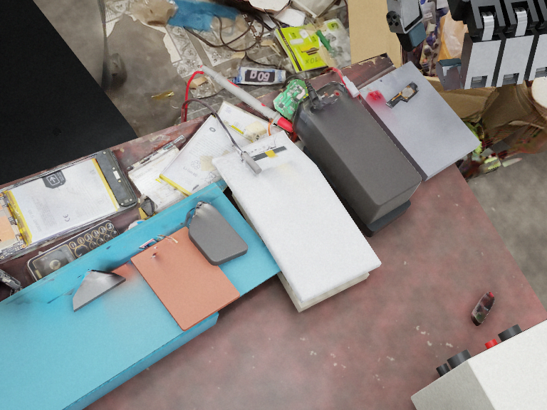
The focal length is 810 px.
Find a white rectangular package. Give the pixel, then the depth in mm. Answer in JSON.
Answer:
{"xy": [285, 181], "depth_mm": 840}

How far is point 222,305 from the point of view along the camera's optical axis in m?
0.772

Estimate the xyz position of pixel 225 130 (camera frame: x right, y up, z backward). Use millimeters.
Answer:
(-51, 79, -868)

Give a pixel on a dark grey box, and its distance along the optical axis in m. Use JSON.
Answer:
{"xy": [378, 179], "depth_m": 0.838}

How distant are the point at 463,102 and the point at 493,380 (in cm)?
107.9

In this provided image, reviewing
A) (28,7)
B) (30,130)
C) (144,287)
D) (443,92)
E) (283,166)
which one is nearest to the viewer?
(144,287)

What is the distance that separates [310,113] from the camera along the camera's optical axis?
0.858 m

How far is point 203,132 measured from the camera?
886mm

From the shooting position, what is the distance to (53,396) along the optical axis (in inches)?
28.13

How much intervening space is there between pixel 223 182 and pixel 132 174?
9.6 cm

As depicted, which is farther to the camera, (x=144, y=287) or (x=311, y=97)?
(x=311, y=97)

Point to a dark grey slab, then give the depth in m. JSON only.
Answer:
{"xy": [209, 231], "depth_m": 0.809}

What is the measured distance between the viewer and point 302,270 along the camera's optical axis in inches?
31.37

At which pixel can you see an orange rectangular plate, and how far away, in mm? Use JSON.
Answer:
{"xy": [204, 284], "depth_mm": 783}

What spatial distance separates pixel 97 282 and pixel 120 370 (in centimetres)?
9.0

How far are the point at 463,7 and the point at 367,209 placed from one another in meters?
0.223

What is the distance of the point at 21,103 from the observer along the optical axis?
1.263 m

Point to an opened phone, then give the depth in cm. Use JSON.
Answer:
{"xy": [50, 216], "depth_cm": 82.1}

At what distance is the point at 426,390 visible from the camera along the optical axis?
766 mm

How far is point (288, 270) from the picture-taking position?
794mm

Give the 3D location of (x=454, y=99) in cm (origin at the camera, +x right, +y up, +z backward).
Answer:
(37.0, 21.6, -165.8)

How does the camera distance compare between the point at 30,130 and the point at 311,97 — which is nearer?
the point at 311,97
